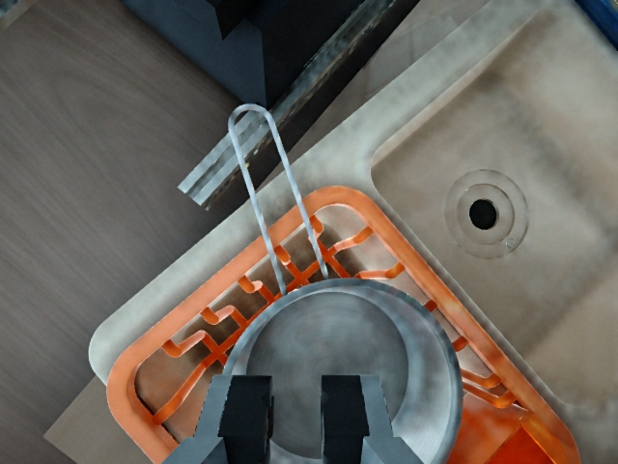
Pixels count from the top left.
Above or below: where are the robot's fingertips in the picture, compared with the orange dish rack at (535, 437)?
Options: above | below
above
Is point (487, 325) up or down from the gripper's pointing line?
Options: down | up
down
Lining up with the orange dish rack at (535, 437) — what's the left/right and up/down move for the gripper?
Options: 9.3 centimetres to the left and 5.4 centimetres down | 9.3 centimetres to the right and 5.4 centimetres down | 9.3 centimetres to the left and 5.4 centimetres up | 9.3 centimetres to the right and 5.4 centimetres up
9.3 centimetres to the right and 5.4 centimetres down
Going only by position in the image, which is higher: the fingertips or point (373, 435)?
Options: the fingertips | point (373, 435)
the fingertips
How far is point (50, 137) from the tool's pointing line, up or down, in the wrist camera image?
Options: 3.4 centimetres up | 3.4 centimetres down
3.4 centimetres up
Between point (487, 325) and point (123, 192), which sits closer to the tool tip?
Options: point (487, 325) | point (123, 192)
point (487, 325)
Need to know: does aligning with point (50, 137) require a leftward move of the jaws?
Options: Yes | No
Yes
